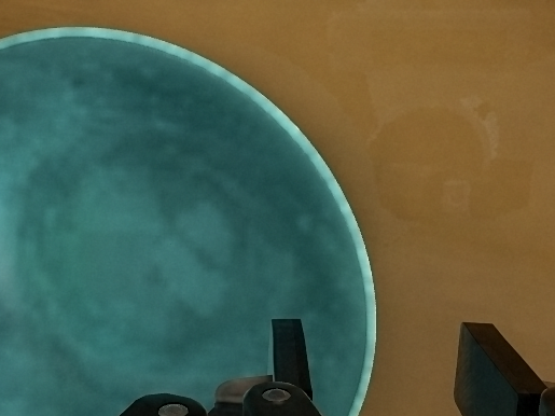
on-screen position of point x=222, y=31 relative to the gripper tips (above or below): above
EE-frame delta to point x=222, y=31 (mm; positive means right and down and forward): [-41, -77, 107]
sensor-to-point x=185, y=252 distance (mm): 274
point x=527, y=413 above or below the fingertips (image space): below
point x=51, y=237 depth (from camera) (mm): 282
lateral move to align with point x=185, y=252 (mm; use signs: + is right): -56
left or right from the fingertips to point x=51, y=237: left
